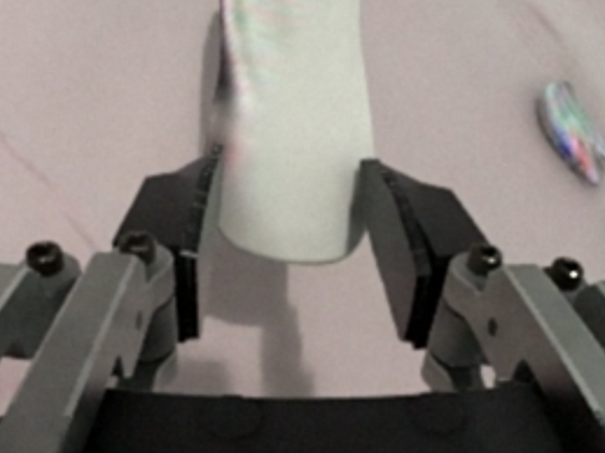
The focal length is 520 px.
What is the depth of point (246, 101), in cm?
14.5
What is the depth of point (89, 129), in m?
0.212
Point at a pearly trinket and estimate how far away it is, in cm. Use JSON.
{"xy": [557, 106], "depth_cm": 34.0}
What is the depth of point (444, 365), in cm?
7.4
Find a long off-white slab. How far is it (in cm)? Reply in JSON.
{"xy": [272, 159], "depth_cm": 13.4}
